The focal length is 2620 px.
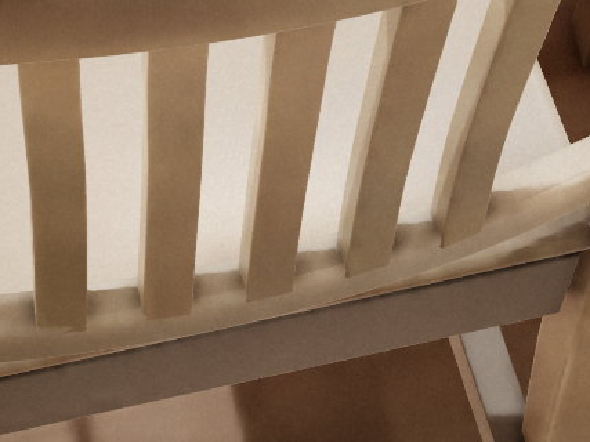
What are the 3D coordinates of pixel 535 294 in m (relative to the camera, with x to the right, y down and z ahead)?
(0.120, 0.037, 1.307)

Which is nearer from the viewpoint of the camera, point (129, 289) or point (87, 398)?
point (129, 289)

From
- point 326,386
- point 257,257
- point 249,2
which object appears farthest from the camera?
point 326,386

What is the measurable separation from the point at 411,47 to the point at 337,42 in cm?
34.3

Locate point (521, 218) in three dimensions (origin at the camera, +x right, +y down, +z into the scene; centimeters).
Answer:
(10.3, -0.1, 119.5)

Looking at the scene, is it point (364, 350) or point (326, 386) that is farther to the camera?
point (326, 386)

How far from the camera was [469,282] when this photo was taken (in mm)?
1275

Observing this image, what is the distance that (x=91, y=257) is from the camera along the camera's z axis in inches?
49.16

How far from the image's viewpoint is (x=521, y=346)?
68.58 inches

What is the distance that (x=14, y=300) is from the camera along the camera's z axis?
45.33 inches

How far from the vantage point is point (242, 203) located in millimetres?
1265

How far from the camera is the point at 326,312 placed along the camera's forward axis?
126.4cm

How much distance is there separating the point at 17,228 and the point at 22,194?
0.064 feet

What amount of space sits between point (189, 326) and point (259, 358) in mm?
119

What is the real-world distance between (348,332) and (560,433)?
0.659 ft

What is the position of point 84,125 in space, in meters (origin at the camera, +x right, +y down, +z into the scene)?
(-0.103, -0.047, 1.286)

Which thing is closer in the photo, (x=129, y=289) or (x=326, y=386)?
(x=129, y=289)

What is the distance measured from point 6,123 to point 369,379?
0.502 meters

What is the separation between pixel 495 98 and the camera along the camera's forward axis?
1.061 meters

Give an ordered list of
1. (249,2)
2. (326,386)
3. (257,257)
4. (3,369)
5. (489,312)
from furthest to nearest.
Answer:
1. (326,386)
2. (489,312)
3. (3,369)
4. (257,257)
5. (249,2)

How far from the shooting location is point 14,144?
128.0cm

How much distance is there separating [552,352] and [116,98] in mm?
278

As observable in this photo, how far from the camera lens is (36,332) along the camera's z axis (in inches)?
45.32
